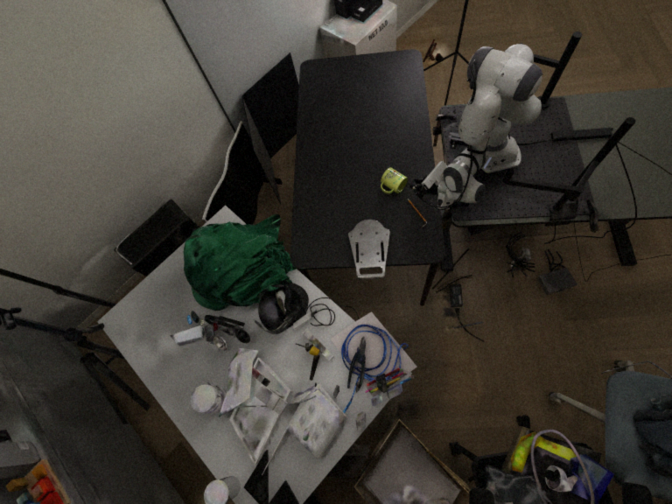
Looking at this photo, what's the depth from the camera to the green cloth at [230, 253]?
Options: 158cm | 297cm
158cm

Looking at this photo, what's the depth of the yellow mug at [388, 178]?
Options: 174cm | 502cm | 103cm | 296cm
174cm

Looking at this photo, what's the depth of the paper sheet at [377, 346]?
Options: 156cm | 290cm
156cm

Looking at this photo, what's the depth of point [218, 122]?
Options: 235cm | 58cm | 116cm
235cm

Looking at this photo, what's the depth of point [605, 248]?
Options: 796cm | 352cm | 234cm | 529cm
234cm

